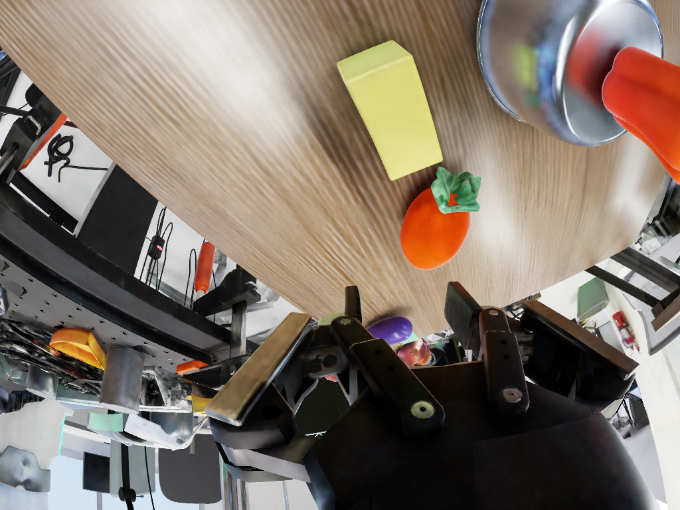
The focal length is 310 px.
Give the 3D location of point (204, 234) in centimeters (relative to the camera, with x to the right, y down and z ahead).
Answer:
(-9.6, -1.5, 20.4)

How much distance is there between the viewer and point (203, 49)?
0.364ft

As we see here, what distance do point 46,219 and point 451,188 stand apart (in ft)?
0.90

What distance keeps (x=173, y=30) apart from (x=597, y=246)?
17.85 inches

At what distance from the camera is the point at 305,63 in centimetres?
12.6

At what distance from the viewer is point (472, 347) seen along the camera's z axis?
0.13m

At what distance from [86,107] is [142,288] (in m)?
0.15

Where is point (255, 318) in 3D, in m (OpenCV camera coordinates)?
(-0.491, 0.368, 1.728)

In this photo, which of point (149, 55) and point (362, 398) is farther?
point (149, 55)

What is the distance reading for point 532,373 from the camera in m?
0.11

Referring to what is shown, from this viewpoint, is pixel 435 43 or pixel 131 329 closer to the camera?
pixel 435 43

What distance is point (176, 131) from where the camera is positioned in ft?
0.46

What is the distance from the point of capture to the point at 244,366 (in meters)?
0.09

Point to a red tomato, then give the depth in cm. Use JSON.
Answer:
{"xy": [429, 249], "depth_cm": 17.9}

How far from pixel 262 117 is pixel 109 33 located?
0.09 m

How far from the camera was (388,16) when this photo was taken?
111mm

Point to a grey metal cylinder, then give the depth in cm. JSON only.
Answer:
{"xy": [117, 396], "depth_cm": 21.7}

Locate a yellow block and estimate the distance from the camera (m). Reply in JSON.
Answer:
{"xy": [380, 91], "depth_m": 0.113}

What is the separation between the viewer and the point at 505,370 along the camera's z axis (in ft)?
0.26

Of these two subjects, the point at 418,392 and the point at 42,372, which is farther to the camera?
the point at 42,372
